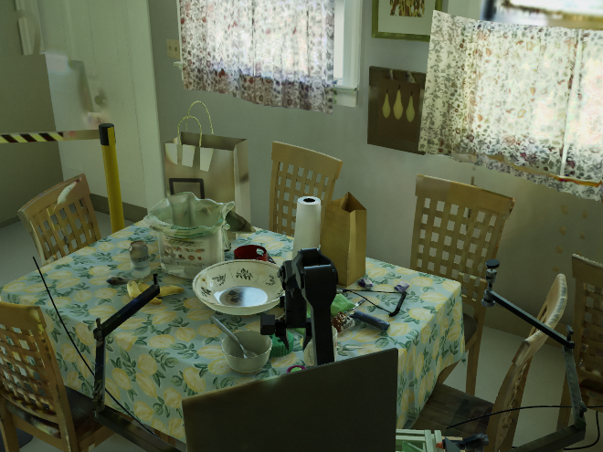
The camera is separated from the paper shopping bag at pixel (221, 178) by 2.70 m.
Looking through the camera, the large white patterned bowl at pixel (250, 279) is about 2.43 m away.
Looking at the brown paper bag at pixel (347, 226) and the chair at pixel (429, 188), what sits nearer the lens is the brown paper bag.
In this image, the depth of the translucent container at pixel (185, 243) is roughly 2.41 m.
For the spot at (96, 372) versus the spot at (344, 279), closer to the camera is the spot at (96, 372).
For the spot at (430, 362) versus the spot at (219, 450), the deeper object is the spot at (430, 362).
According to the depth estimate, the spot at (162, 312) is 2.27 m from the camera.
